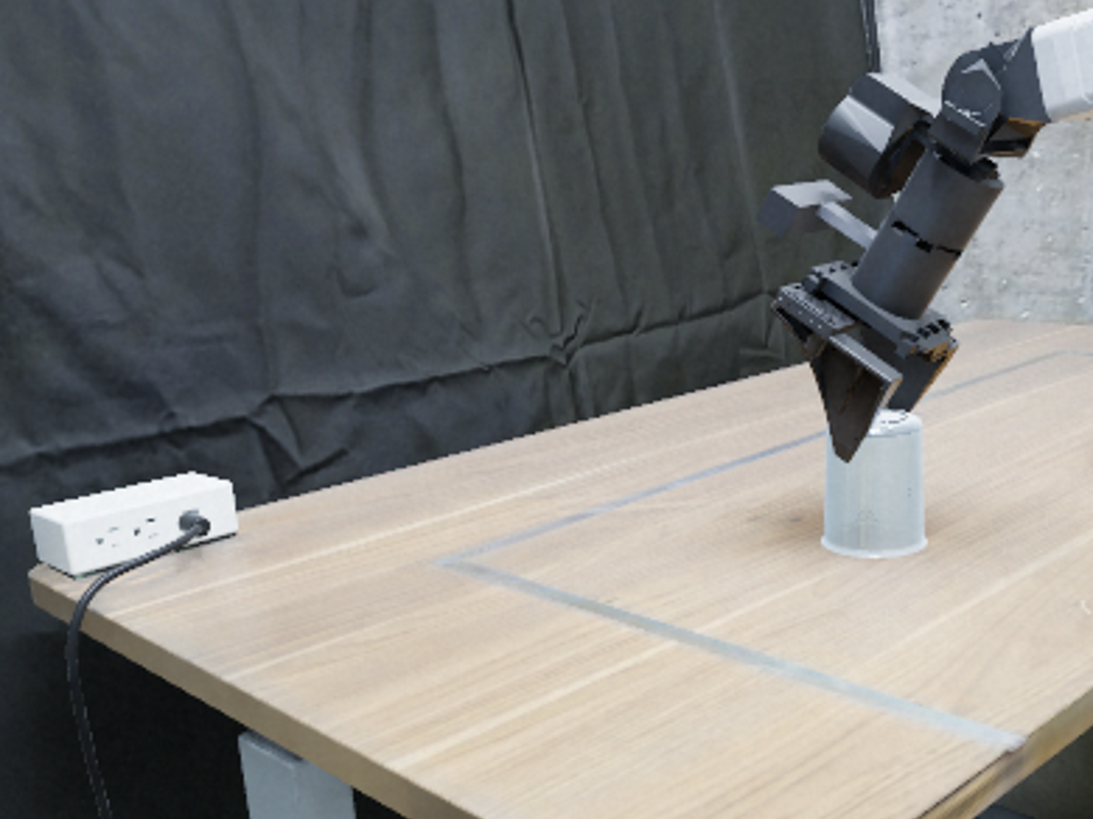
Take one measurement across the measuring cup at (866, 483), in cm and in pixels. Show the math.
Actual size ≈ 6.8 cm
Edges: (824, 483), (921, 483)
Apparent size = 921 − 824 = 97 px
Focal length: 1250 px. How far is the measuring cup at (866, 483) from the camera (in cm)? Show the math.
Depth = focal length × actual size ÷ apparent size = 1250 × 6.8 ÷ 97 = 87.6 cm
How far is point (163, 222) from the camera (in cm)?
113.0
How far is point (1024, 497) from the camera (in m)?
1.01
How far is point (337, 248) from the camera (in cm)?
127.7
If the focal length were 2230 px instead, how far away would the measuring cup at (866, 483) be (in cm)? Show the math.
Depth = focal length × actual size ÷ apparent size = 2230 × 6.8 ÷ 97 = 156.3 cm
